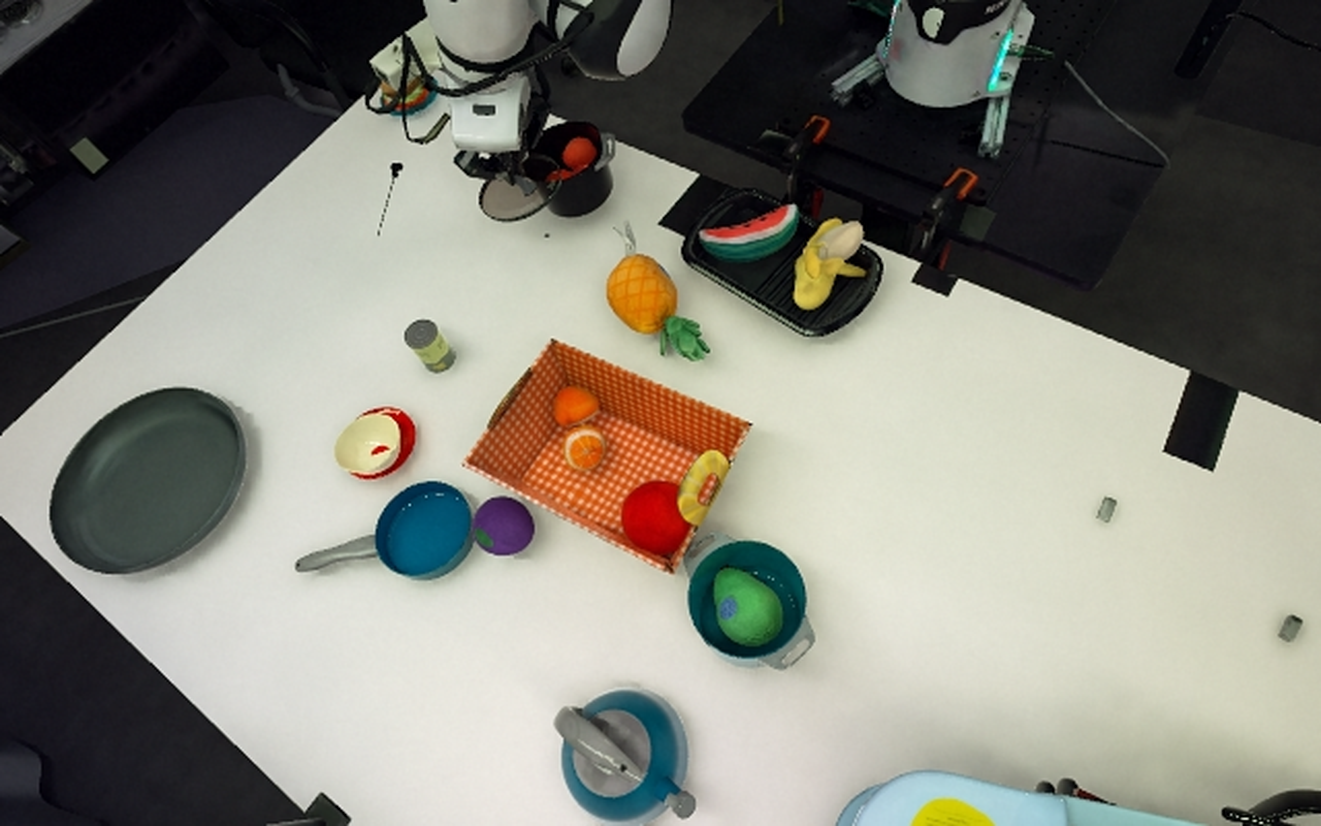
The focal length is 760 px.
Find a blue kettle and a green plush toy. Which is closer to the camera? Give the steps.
Blue kettle: pixel (585, 736), depth ~ 64.3 cm
Green plush toy: pixel (744, 601), depth ~ 73.9 cm
Compare the depths: 64.3 < 73.9
Answer: blue kettle
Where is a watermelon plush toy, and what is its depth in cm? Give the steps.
Position in the image: (772, 234)
Endpoints: (707, 251), (796, 225)
Span in pixels = sqrt((796 - 707)**2 + (251 - 225)**2) = 93 px
Actual span ~ 11.8 cm
Depth = focal length * actual span / span in pixels = 760 * 11.8 / 93 = 96.4 cm
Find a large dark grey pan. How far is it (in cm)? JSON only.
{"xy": [104, 506], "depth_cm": 95.6}
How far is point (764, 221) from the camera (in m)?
0.966
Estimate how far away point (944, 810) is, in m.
0.514
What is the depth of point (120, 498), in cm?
95.9
